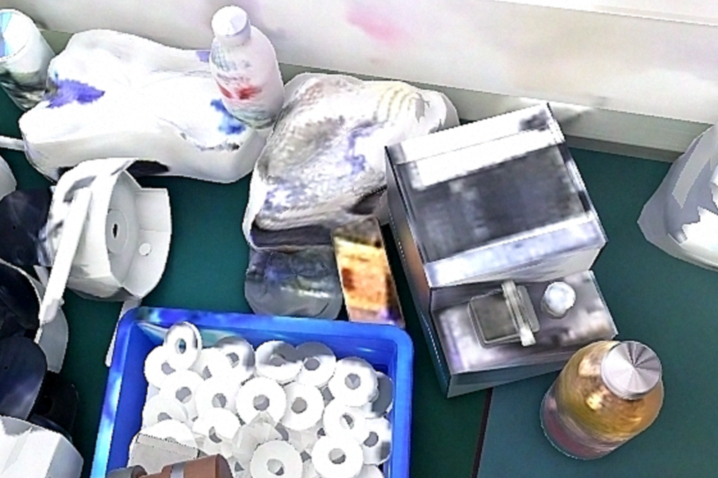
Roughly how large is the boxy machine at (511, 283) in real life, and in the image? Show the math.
Real size: about 21.8 cm
Endpoints: (469, 123), (536, 375)
Apparent size = sqrt((536 - 469)^2 + (375 - 123)^2) = 261 px
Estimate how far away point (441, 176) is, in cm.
68.5
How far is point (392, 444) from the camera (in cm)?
70.0
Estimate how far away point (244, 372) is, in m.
0.734
